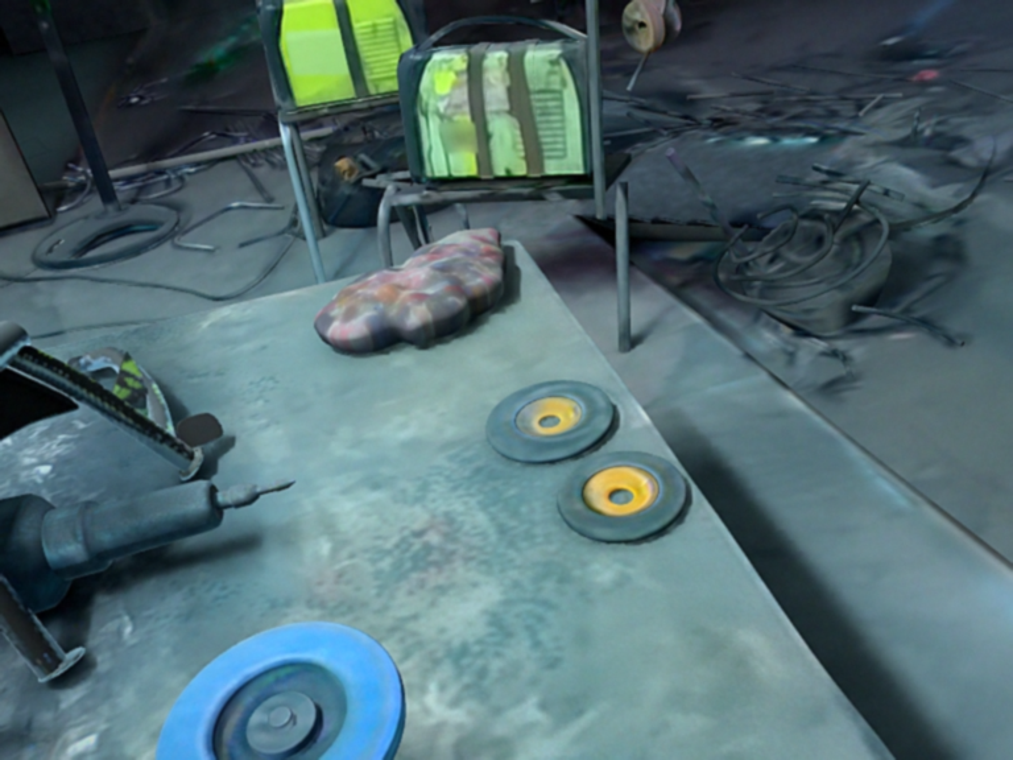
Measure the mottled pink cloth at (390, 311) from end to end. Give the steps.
Physical size ≈ 19.5 cm
Endpoints: (325, 343), (506, 257)
Apparent size = √((506 - 325)² + (343 - 257)²) = 200 px
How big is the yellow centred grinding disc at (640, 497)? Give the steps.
Physical size ≈ 8.3 cm
Endpoints: (556, 497), (687, 497)
Apparent size = 687 - 556 = 131 px
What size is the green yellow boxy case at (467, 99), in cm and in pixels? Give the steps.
Physical size ≈ 28.7 cm
Endpoints: (399, 102), (589, 94)
Apparent size = √((589 - 399)² + (102 - 94)²) = 190 px
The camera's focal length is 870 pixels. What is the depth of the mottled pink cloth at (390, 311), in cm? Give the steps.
Depth = focal length · physical size / apparent size = 870 · 19.5 / 200 = 84.8 cm
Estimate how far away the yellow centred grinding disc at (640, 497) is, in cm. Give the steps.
Depth = focal length · physical size / apparent size = 870 · 8.3 / 131 = 55.1 cm
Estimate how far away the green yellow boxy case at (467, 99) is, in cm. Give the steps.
Depth = focal length · physical size / apparent size = 870 · 28.7 / 190 = 131.4 cm
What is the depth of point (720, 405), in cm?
122.3
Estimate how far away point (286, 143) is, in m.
1.686
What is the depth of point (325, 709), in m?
0.360
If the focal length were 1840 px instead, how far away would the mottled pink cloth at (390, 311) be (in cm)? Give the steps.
Depth = focal length · physical size / apparent size = 1840 · 19.5 / 200 = 179.4 cm
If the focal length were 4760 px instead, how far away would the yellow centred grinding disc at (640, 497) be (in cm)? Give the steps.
Depth = focal length · physical size / apparent size = 4760 · 8.3 / 131 = 301.6 cm
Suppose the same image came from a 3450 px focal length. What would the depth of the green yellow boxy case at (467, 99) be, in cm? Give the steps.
Depth = focal length · physical size / apparent size = 3450 · 28.7 / 190 = 521.1 cm
